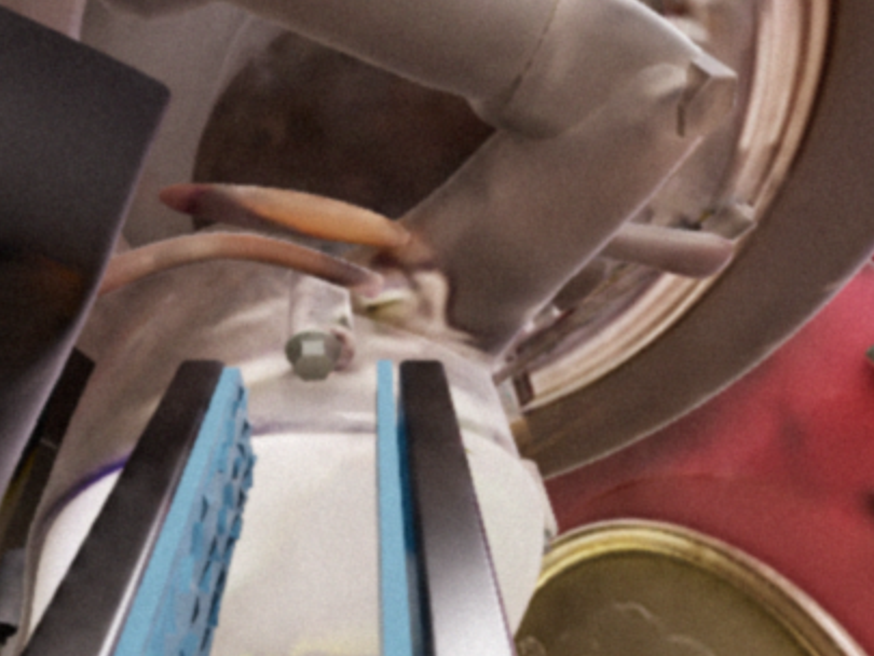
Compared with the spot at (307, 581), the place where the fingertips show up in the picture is higher.
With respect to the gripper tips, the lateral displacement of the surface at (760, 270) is 171 millimeters right.
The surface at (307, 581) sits 45 millimeters from the gripper's fingertips.
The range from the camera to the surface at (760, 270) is 234 millimeters.
